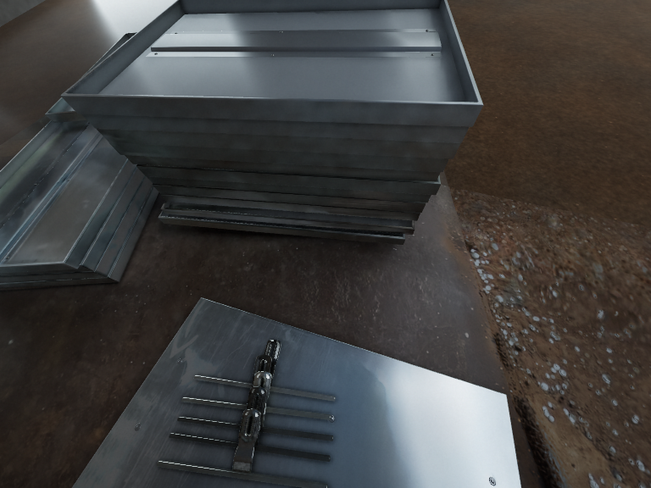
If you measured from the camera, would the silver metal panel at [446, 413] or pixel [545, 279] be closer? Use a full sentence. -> Between the silver metal panel at [446, 413] and pixel [545, 279], the lens is nearest to the silver metal panel at [446, 413].
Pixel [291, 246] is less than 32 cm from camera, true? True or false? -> false
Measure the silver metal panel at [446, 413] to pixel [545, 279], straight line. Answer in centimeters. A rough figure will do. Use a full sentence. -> A string stretched from the silver metal panel at [446, 413] to pixel [545, 279] would measure 40 cm.
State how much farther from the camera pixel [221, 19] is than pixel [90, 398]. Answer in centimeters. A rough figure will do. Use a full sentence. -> The depth of pixel [221, 19] minus the depth of pixel [90, 398] comes out to 8 cm.
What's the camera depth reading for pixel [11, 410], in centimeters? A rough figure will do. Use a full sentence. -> Pixel [11, 410] has a depth from the camera of 44 cm.
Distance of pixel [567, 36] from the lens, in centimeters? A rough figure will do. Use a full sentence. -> The distance between the camera and pixel [567, 36] comes out to 104 cm.
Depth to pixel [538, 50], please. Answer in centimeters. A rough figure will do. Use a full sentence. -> Measured from the camera, pixel [538, 50] is 99 cm away.
